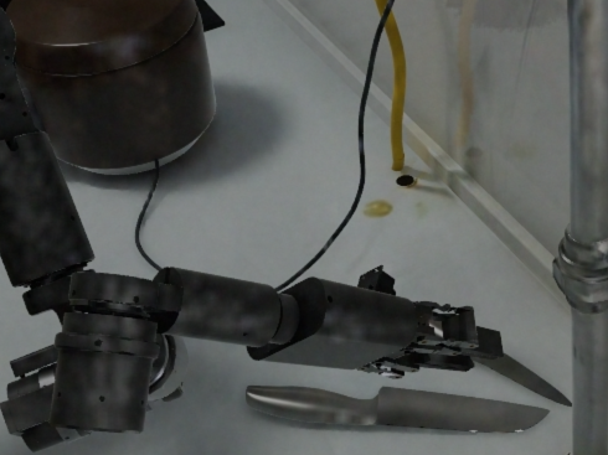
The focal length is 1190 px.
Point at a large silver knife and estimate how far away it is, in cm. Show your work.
Position in the image: (407, 408)
Endpoints: (245, 398), (545, 416)
Size in the image = sqrt((545 - 245)^2 + (416 - 398)^2) = 301 px
Real size ≈ 29.5 cm
Depth = focal length * real size / size in the image = 1190 * 29.5 / 301 = 116.6 cm
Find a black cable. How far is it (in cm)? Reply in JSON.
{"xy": [339, 229], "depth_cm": 116.3}
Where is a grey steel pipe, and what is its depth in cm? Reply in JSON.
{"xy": [585, 285], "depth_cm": 92.8}
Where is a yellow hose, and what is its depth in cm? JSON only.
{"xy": [391, 32], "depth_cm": 130.1}
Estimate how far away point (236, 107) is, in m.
1.605
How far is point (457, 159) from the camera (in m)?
1.417
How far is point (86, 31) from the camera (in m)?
1.366
